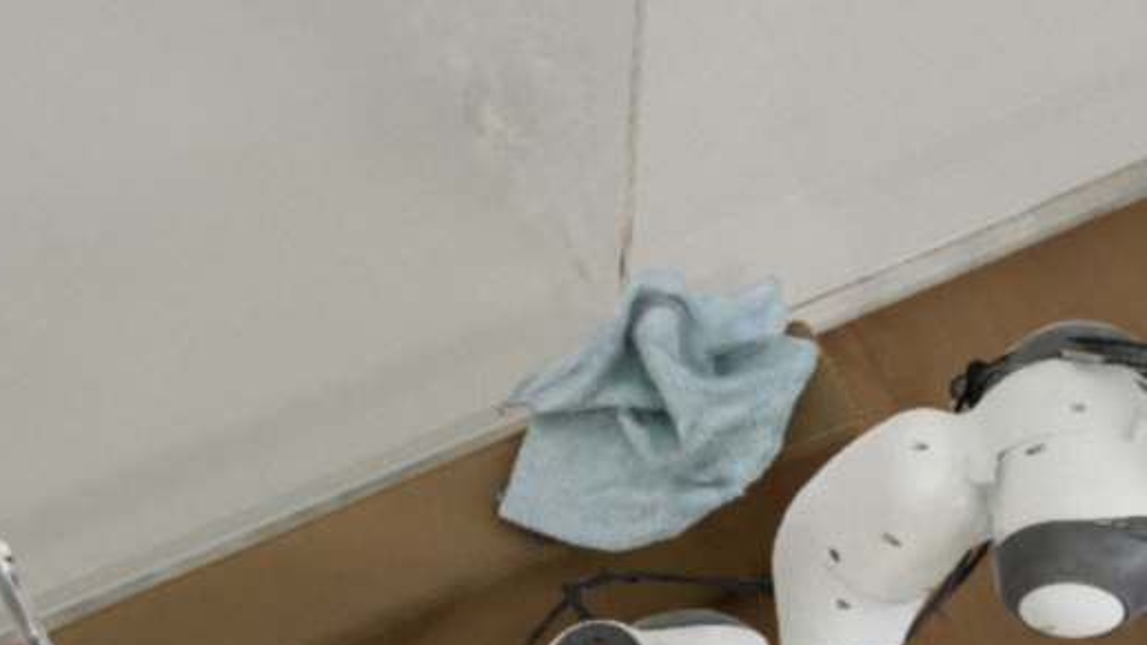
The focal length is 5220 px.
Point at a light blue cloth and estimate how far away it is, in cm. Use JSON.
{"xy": [631, 464], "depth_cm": 396.0}
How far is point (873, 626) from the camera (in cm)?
349.6
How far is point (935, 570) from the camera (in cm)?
344.9
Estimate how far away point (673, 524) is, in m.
3.935
